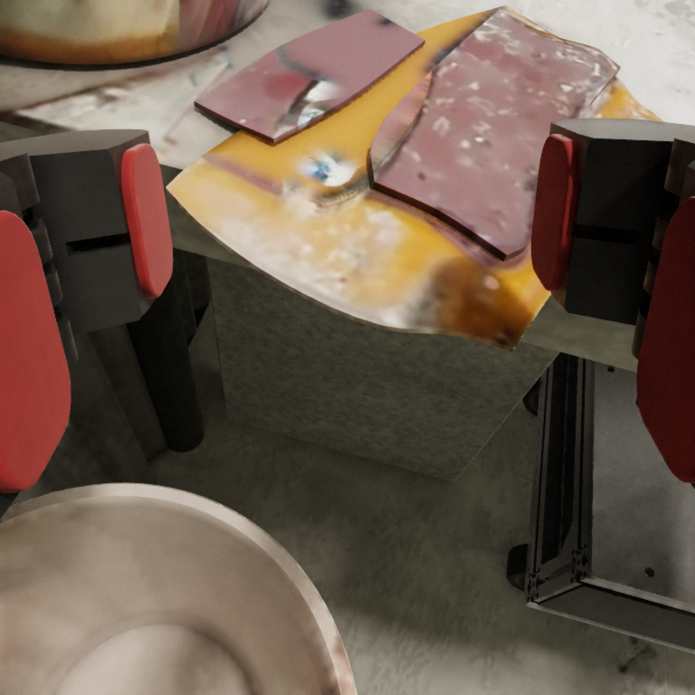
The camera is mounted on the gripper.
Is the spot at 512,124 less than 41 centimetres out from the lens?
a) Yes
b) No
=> a
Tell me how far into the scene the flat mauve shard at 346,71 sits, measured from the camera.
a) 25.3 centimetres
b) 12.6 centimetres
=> a
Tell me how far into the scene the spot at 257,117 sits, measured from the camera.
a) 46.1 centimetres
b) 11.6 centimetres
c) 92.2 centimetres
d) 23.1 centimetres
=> d
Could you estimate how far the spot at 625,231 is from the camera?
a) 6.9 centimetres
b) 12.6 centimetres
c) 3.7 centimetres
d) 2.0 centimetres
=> b
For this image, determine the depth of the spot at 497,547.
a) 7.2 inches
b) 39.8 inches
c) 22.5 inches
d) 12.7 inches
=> b
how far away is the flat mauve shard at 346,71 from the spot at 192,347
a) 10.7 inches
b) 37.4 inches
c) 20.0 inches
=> b
